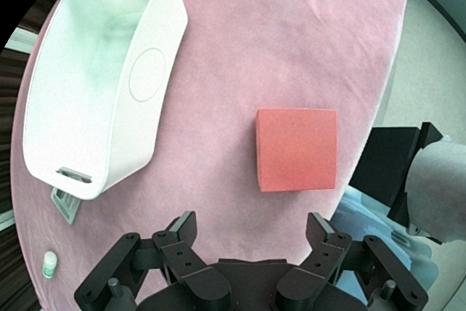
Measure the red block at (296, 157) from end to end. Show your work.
Actual span ≈ 7.2 cm
Edge pixels: (296, 108), (296, 190)
Apparent span = 190 - 108 = 82 px
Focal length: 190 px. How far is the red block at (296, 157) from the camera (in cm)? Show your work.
Distance from the camera = focal length * actual span / apparent span = 190 * 7.2 / 82 = 16.7 cm
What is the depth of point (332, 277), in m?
0.078
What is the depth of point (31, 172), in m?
0.119
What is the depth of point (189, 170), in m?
0.234
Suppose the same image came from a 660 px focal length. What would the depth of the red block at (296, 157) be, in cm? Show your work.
Distance from the camera = focal length * actual span / apparent span = 660 * 7.2 / 82 = 58.0 cm
